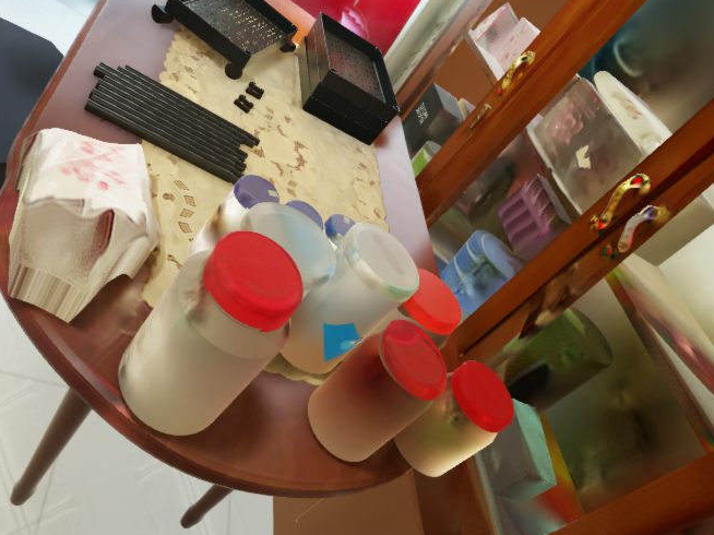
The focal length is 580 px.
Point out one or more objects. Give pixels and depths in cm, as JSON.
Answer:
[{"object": "white package", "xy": [97, 183], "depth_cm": 66.5}, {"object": "black tray", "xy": [328, 113], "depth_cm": 128.7}, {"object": "jar", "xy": [189, 391], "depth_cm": 54.4}, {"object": "glass cabinet door", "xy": [656, 510], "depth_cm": 65.4}]

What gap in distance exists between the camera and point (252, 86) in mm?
1198

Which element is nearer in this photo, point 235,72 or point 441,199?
point 235,72

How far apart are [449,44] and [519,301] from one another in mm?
815

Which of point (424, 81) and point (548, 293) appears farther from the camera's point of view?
point (424, 81)

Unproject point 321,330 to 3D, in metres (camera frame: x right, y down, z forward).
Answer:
(-0.044, 0.077, 0.716)

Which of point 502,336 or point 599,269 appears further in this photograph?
point 502,336

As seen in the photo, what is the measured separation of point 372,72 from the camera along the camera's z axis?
1.48 metres

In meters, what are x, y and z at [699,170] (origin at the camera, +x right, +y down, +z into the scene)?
(0.449, -0.127, 0.760)

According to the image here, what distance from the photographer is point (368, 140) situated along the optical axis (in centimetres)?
134.9

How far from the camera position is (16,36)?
5.299 feet

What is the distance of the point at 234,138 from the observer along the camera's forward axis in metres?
1.01

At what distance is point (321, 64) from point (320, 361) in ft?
2.55

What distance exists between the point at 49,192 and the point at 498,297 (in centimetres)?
71.0

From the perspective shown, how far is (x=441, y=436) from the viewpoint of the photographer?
2.401ft

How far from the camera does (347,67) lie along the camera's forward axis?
139.5 centimetres

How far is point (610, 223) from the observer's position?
872 mm

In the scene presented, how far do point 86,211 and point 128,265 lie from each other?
0.283 feet
